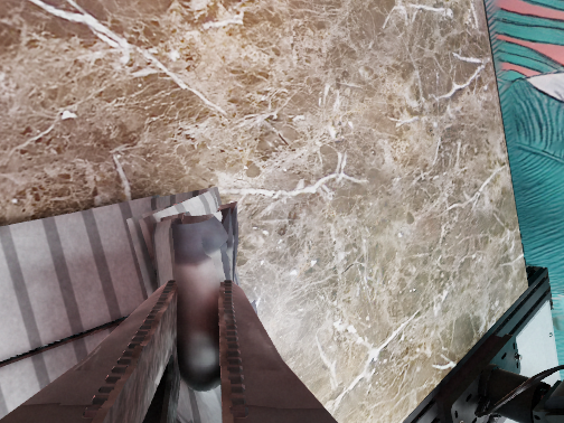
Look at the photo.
- 3D dist the point at (x=304, y=198) to the point at (x=426, y=19): 326 mm
- measured depth of the point at (x=27, y=40): 204 mm
- the point at (x=257, y=56) depth: 322 mm
- distance from camera to the point at (x=304, y=198): 353 mm
- farther from viewpoint the point at (x=247, y=198) vs the point at (x=168, y=143): the point at (x=247, y=198)
- the point at (x=456, y=330) depth value: 530 mm
- camera depth of the point at (x=426, y=19): 495 mm
- point-to-point distance the point at (x=247, y=198)–the point at (x=456, y=330): 407 mm
